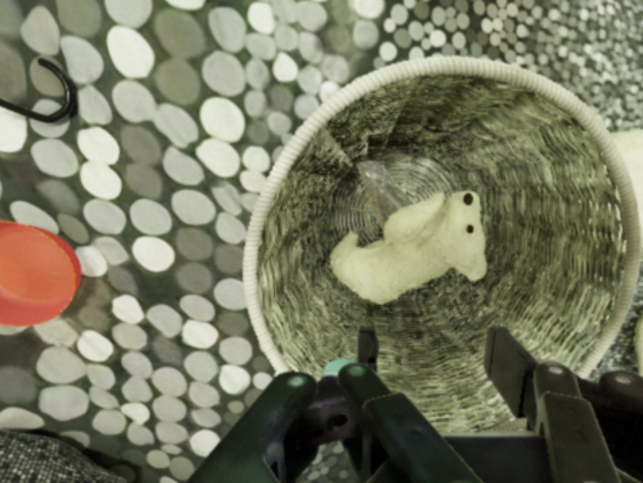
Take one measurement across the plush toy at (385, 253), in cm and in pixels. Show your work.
Physical size ~ 16.6 cm
Endpoints: (333, 267), (482, 230)
Size in the image = sqrt((482 - 333)**2 + (267 - 230)**2) = 154 px
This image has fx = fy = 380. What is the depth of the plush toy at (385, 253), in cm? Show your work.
Depth = focal length * physical size / size in the image = 380 * 16.6 / 154 = 41.0 cm
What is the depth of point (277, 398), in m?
0.106
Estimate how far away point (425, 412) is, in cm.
34.2
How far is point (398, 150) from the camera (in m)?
0.482
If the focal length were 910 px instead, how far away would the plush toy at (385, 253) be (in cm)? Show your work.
Depth = focal length * physical size / size in the image = 910 * 16.6 / 154 = 98.1 cm
